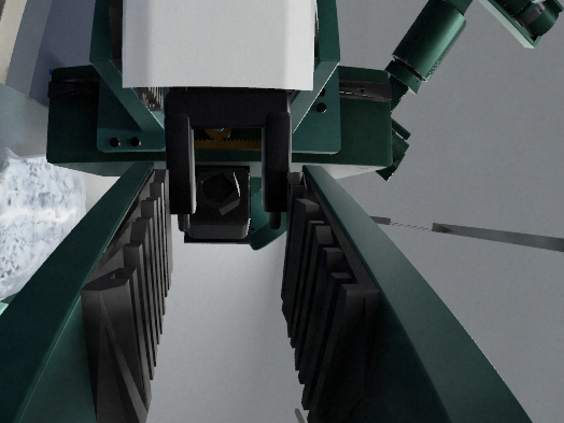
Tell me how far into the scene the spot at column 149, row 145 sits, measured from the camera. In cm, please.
13.8cm
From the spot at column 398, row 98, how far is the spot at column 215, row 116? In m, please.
0.523m
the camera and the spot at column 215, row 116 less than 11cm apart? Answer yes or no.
yes
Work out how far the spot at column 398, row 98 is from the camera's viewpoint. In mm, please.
538mm
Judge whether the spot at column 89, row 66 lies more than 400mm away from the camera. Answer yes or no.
no
